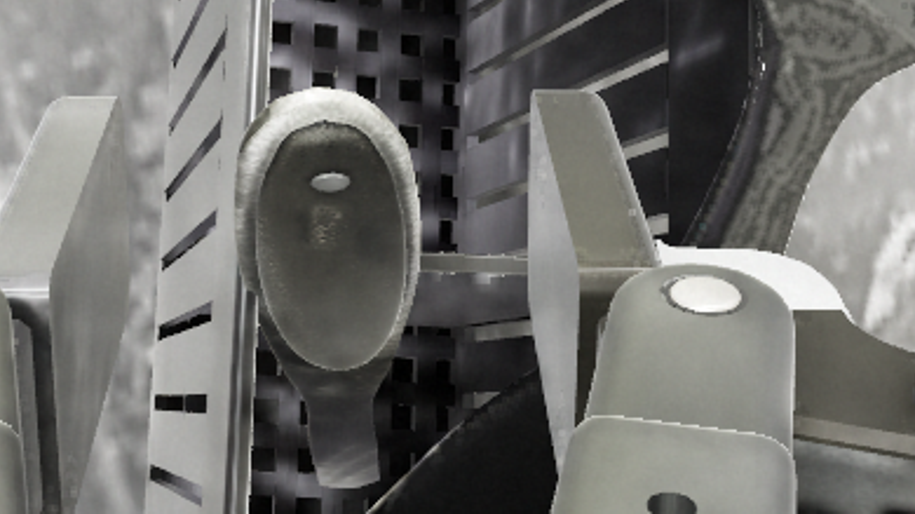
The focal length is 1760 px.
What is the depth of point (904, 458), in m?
0.108
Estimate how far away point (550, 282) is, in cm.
14.2
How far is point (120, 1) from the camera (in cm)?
29.8
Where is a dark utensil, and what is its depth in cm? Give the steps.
Location: (353, 301)
Edge pixels: (244, 287), (415, 287)
Span in the image = 415 - 244 = 171 px
Real span ≈ 1.8 cm
Distance from the camera = focal length · real span / span in the image = 1760 · 1.8 / 171 = 18.5 cm
